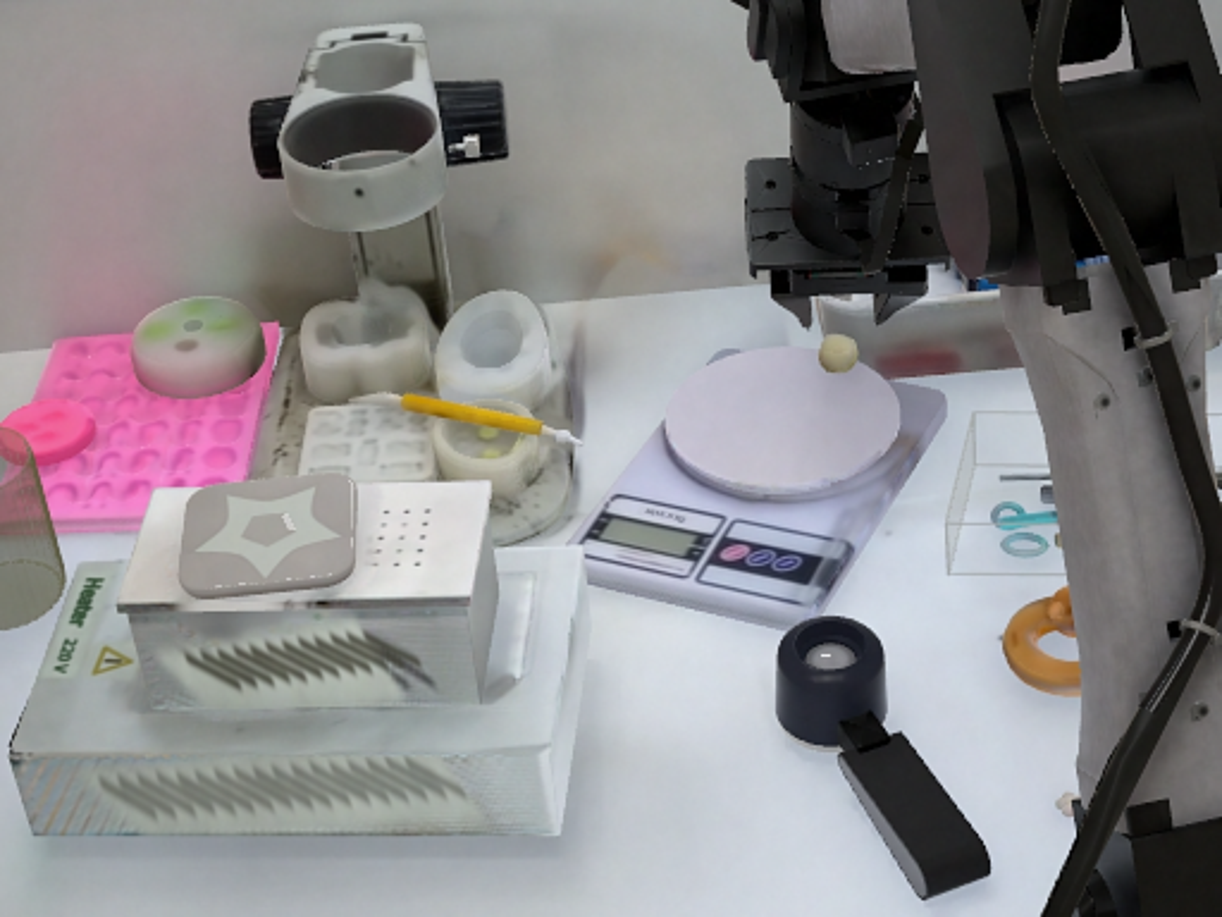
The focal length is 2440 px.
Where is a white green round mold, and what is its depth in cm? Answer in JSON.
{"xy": [192, 352], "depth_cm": 137.5}
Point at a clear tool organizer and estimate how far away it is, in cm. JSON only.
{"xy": [1003, 552], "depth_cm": 121.0}
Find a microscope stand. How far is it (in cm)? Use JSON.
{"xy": [368, 99], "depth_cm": 125.5}
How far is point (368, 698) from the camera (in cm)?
107.5
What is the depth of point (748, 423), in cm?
129.8
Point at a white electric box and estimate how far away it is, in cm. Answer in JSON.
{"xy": [352, 736], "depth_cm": 106.4}
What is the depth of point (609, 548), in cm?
124.1
